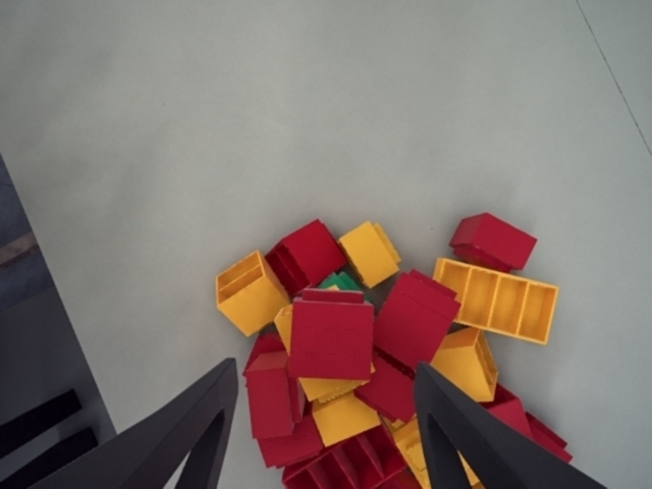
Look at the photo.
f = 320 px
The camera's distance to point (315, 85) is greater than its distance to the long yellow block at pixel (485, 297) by 0.031m.
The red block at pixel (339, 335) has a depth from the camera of 0.125m.
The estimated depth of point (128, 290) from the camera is 0.205m.
